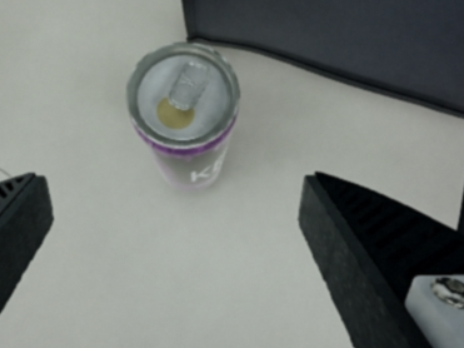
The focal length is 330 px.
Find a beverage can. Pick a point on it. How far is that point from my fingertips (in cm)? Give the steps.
Where the fingertips would meet: at (175, 196), depth ≈ 12.9 cm
Beverage can: at (165, 95), depth ≈ 16.1 cm
Forward = object depth − fingertip depth = 16.1 − 12.9 = 3.2 cm
Right of the fingertips ≈ -0.7 cm
Down from the fingertips ≈ -4.5 cm
Straight-line distance = √(forward² + right² + down²) = √(3.2² + (-0.7)² + (-4.5)²) = 5.6 cm
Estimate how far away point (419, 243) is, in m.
0.093
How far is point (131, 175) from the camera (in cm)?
30.4
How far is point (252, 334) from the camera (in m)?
0.271
